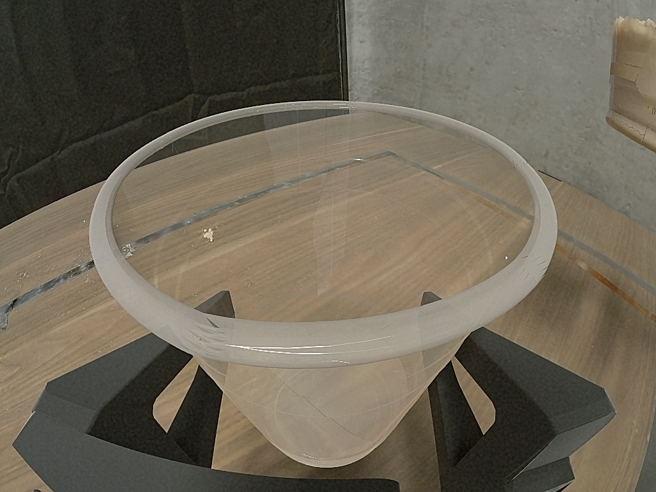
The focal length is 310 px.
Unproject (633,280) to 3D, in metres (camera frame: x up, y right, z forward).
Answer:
(-0.041, 0.370, 0.249)

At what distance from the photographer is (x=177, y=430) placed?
82 mm

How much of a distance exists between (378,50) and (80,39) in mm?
661

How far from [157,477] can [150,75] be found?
599mm

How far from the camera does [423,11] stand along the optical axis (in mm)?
535

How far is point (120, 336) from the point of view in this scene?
20.3 cm

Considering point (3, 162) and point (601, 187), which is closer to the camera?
point (3, 162)

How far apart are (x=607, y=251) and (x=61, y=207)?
0.806 meters

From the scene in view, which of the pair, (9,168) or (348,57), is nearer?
(9,168)

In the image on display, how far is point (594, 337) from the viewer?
19.6 centimetres

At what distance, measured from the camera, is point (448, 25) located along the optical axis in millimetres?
511

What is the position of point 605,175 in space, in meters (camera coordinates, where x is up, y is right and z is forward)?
(0.124, 0.491, 0.391)

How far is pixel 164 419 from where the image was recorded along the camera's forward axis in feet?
0.509

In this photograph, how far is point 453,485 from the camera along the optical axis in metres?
0.070

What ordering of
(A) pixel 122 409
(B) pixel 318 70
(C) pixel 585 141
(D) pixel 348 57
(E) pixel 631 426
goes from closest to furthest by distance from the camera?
1. (A) pixel 122 409
2. (E) pixel 631 426
3. (C) pixel 585 141
4. (B) pixel 318 70
5. (D) pixel 348 57

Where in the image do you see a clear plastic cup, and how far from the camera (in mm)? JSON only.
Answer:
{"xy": [446, 210], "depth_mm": 88}

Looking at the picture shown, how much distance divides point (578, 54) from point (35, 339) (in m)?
0.819

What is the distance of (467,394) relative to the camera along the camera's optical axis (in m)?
0.173
